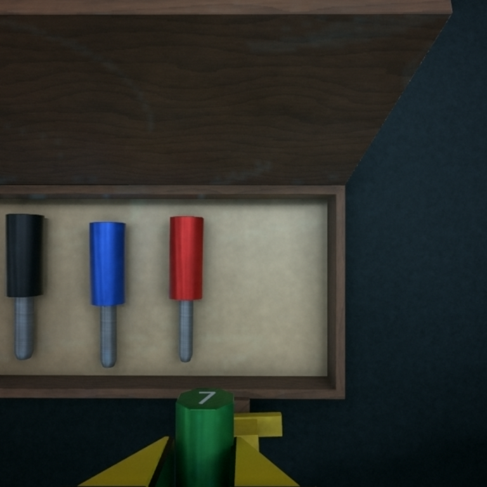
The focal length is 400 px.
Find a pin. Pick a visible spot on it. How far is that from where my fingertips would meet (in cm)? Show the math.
Where the fingertips would meet: pixel (207, 447), depth ≈ 13.5 cm
Pin: pixel (109, 260), depth ≈ 21.4 cm
Ahead = object depth − fingertip depth = 21.4 − 13.5 = 7.9 cm
Right of the fingertips ≈ -6.0 cm
Down from the fingertips ≈ -5.9 cm
Total distance = √(ahead² + right² + down²) = √(7.9² + (-6.0)² + (-5.9)²) = 11.5 cm
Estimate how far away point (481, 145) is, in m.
0.236
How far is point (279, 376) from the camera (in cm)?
22.9
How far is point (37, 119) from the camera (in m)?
0.149
